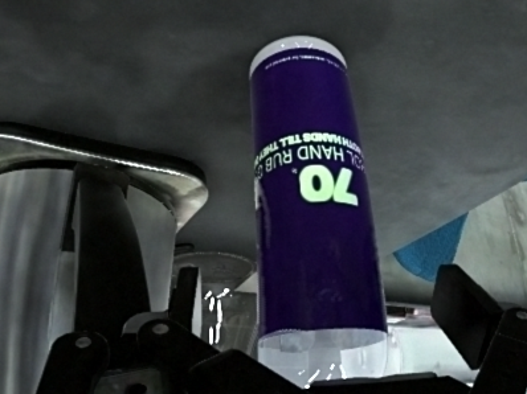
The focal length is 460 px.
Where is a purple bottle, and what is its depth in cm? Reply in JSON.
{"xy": [322, 314], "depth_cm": 14.0}
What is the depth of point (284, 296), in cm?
14.9
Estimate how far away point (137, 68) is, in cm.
21.2
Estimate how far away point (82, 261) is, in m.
0.183
